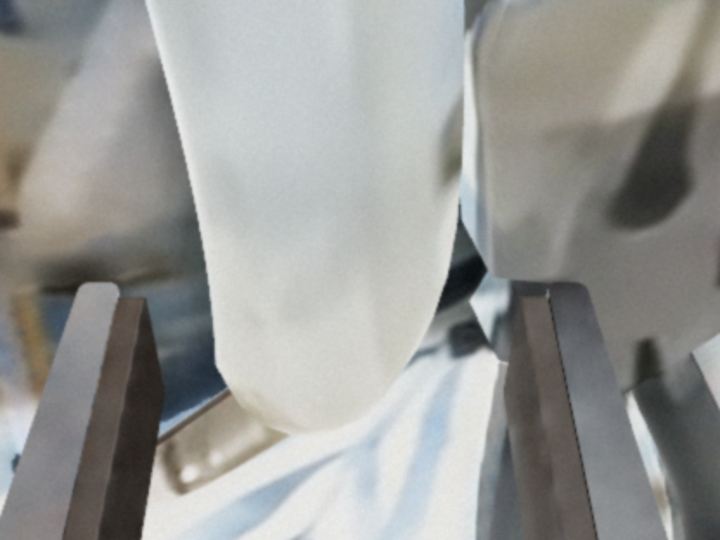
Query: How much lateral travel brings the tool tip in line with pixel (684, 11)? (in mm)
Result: Right 38 mm.
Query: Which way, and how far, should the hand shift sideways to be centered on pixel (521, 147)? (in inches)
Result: Right 0.8 in.
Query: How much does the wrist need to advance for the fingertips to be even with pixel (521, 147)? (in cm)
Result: ~1.4 cm.
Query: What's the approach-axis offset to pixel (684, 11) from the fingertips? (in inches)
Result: ~0.7 in.
